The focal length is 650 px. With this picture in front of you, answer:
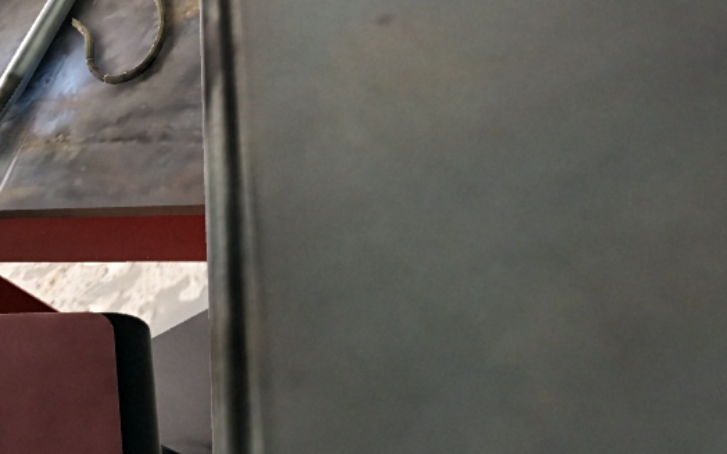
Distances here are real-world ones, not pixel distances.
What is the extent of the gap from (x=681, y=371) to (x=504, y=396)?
0.044 feet

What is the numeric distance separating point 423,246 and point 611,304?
1.8cm

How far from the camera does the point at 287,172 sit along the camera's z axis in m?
0.075

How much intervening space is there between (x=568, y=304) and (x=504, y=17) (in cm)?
3.8

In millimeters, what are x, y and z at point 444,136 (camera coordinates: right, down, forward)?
(9, -9, 69)

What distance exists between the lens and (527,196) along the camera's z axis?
2.41 inches

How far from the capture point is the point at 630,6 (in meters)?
0.070

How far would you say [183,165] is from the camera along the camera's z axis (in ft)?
0.800

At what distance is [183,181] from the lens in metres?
0.239

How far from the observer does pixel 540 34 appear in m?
0.073

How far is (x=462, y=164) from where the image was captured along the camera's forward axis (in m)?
0.066

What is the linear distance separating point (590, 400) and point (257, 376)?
3.0 cm

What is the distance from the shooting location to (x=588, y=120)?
0.064 metres

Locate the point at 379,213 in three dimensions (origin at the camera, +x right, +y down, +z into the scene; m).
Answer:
(0.002, -0.001, 0.067)

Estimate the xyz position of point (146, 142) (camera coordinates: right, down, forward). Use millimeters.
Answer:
(-83, -31, 261)

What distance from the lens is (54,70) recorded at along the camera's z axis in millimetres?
319
